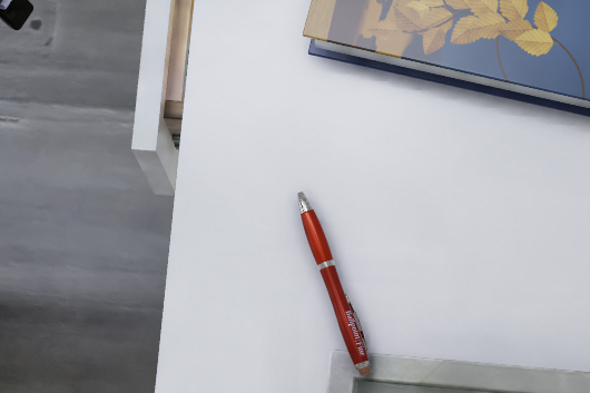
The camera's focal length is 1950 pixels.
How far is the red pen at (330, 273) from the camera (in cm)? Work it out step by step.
Real span ~ 13.5 cm
Opposite edges: (301, 191), (367, 373)
Span in the image = sqrt((367 - 301)**2 + (373 - 191)**2) = 194 px
Depth = focal length * real span / span in the image = 1950 * 13.5 / 194 = 135.7 cm
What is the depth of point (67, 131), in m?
2.289
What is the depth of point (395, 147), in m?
1.361
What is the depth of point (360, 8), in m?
1.335
